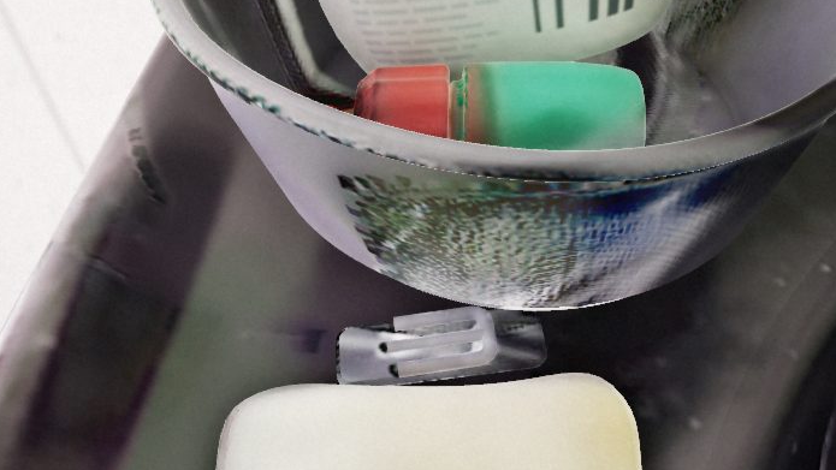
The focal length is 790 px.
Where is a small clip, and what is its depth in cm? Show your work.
Pixel: (418, 361)
Opposite edges: (335, 358), (542, 332)
Size in the image = √((542 - 335)² + (358 - 332)²) = 209 px
Actual size ≈ 4.8 cm
Distance from the camera = focal length · actual size / size in the image = 790 · 4.8 / 209 = 18.1 cm
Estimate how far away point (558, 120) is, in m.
0.152
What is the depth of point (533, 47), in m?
0.176
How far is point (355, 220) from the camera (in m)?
0.143
